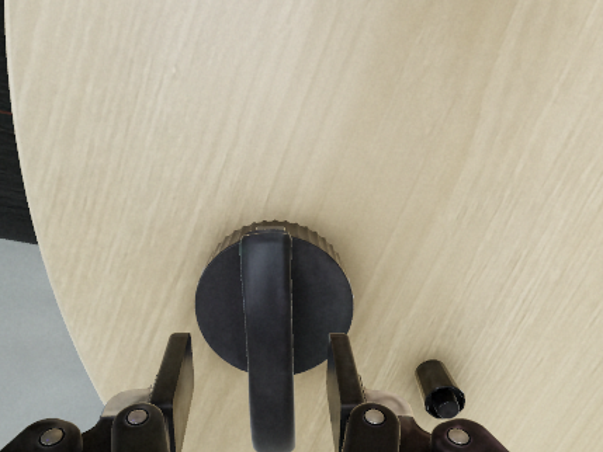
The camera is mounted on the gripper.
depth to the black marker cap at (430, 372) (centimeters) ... 23.7
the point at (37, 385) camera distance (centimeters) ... 57.1
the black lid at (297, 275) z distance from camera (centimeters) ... 20.9
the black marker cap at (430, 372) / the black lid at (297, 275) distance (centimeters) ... 8.3
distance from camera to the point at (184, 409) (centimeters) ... 14.7
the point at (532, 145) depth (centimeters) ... 21.6
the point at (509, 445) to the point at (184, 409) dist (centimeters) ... 19.3
